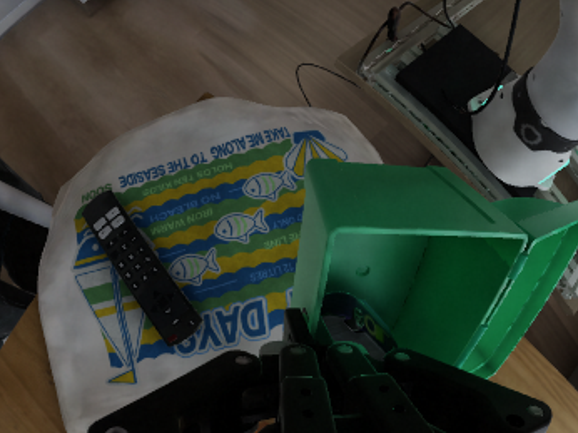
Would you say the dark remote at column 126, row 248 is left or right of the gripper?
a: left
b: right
a
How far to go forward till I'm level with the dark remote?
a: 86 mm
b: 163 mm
b
